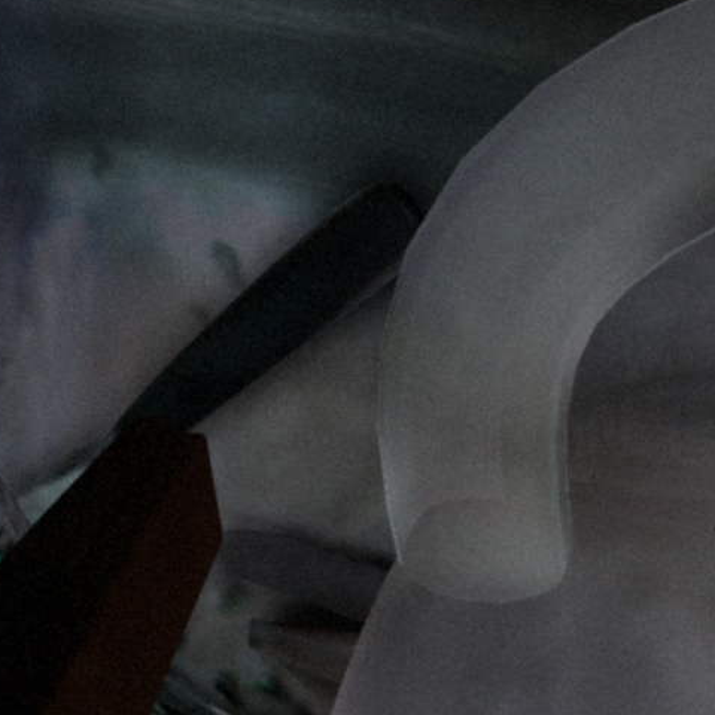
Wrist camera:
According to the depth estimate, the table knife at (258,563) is 0.175 m from the camera.
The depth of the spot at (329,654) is 0.159 m.
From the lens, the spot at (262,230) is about 0.163 m away.
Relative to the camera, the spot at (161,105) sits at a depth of 0.162 m.
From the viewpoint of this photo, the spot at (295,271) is 0.149 m away.
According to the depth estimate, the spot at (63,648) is 0.039 m from the camera.
